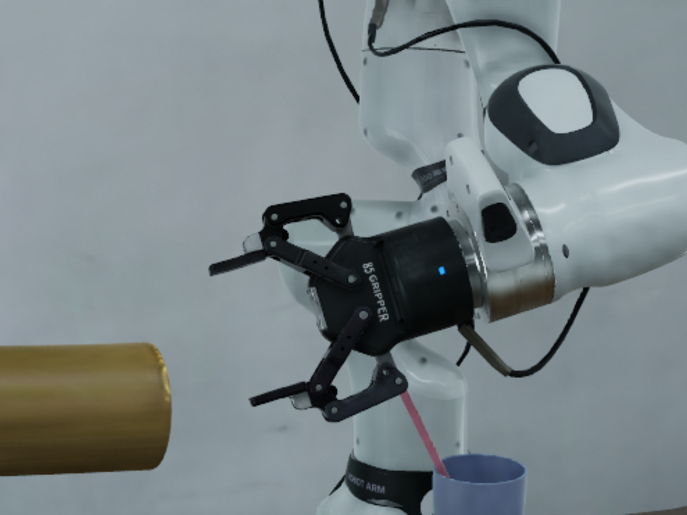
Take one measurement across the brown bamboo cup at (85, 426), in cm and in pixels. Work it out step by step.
Actual span ≈ 7.9 cm
Opposite edges: (83, 344), (87, 473)
Span in pixels = √((87 − 83)² + (473 − 344)²) = 129 px
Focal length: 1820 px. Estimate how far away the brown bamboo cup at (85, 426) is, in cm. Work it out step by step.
Distance = focal length × actual span / span in pixels = 1820 × 7.9 / 129 = 111.5 cm
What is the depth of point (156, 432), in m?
1.115
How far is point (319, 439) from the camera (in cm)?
224.0
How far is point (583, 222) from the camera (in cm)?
122.7
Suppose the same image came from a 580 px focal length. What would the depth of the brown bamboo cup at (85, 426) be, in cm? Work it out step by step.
Distance = focal length × actual span / span in pixels = 580 × 7.9 / 129 = 35.5 cm
